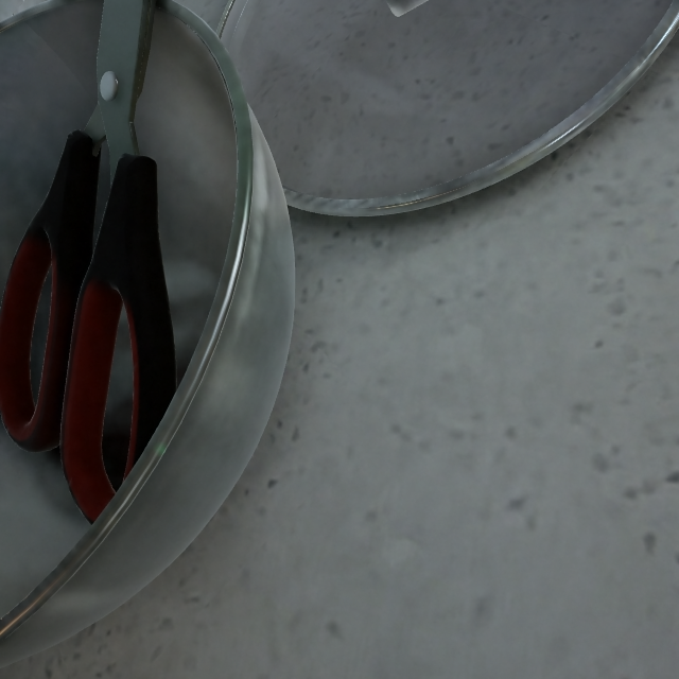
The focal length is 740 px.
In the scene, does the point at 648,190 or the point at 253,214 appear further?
the point at 648,190

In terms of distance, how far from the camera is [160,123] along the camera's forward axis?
246 millimetres

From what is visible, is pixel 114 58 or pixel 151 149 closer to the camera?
pixel 114 58

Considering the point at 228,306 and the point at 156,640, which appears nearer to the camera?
the point at 228,306

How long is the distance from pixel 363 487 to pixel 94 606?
0.240 ft

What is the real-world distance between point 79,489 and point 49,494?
3.1cm

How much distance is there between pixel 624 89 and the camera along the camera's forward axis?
0.196m

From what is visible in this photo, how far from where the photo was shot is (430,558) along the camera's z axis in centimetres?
18.1

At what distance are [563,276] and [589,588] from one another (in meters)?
0.078

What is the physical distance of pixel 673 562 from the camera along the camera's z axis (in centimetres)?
15.6

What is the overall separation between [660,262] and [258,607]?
0.447ft

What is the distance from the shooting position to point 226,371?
0.148m

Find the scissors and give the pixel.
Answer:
(67, 226)

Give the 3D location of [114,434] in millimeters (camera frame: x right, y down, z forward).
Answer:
(-75, 31, 245)

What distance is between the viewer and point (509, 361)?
0.626 feet

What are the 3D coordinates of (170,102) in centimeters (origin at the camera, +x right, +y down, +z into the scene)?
(-5.4, -7.6, 23.6)

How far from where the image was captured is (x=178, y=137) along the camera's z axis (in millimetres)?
245

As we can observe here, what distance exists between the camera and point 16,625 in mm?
134
